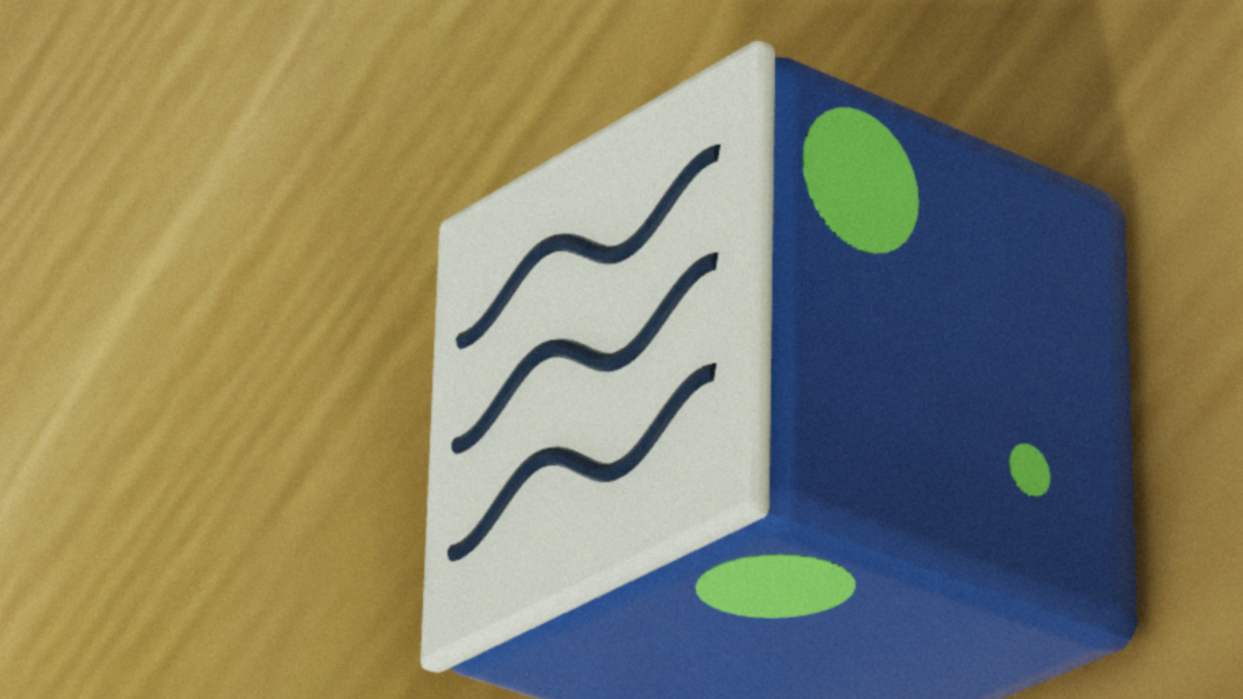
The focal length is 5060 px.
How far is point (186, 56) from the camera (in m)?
0.744
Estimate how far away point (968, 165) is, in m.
0.550
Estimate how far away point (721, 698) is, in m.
0.557
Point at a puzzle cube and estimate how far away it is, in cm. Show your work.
Pixel: (793, 333)
Opposite edges: (432, 394), (1130, 424)
Apparent span = sqrt((1130 - 432)**2 + (424 - 394)**2) = 699 px
Physical span ~ 7.7 cm
Distance = focal length * physical span / apparent span = 5060 * 7.7 / 699 = 55.7 cm
